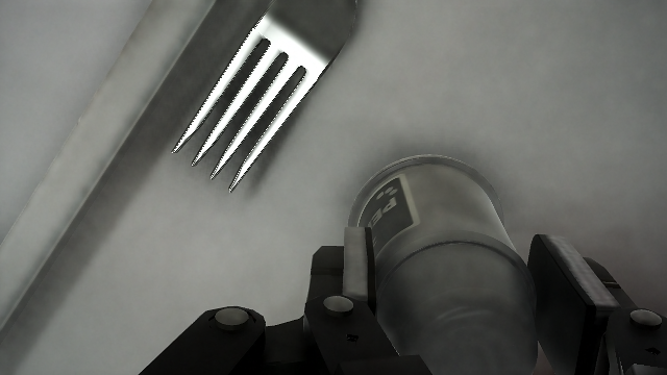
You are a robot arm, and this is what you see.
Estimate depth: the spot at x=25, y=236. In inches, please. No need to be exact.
8 in
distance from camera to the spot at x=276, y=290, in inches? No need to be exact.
9 in
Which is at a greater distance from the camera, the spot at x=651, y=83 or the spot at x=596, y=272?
the spot at x=651, y=83
